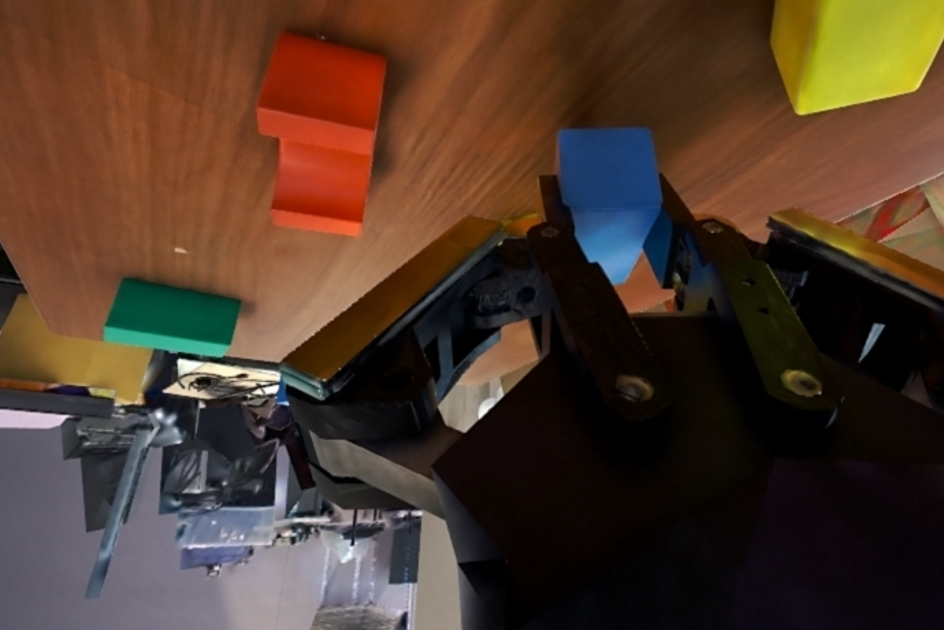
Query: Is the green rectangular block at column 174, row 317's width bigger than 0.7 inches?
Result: yes
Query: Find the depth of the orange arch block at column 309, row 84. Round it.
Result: 5 inches
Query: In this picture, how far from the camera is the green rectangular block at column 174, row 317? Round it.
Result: 11 inches
